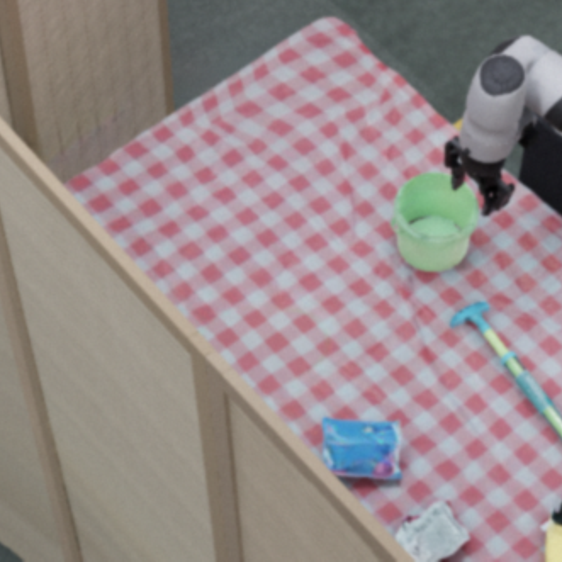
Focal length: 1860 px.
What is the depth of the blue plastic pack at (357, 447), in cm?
307.5
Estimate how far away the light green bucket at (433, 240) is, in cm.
319.2
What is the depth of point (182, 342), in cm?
205.3
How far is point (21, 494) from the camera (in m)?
3.313
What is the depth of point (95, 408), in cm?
260.6
